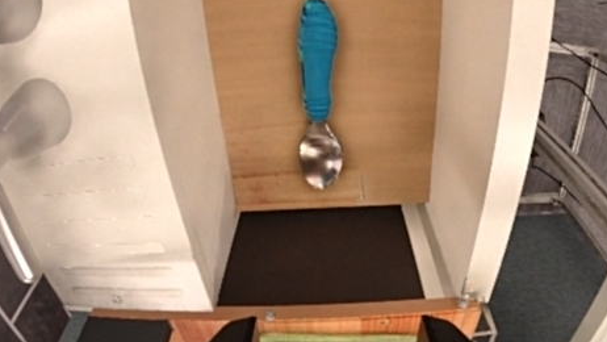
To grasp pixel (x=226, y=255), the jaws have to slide left.
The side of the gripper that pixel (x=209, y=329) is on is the left.
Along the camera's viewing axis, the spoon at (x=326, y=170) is 11.9 inches out.
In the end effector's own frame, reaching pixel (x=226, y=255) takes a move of 3.1 inches to the left, 2.5 inches down and 6.0 inches forward.
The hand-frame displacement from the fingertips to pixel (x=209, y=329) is 3.2 inches to the left, 3.4 inches down and 3.7 inches forward.
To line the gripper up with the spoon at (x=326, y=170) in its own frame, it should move 0.2 inches to the left and 0.4 inches down.
